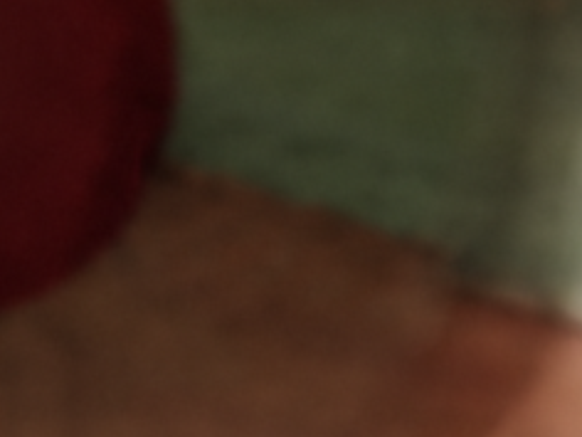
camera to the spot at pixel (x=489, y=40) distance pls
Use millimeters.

about 124 millimeters

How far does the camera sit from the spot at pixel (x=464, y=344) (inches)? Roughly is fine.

about 5 inches

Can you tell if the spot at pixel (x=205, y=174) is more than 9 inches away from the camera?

nope

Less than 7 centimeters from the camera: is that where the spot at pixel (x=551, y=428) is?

nope

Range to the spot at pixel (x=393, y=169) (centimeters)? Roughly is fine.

about 13 centimeters

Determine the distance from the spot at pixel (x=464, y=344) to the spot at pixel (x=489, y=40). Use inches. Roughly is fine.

about 1 inch

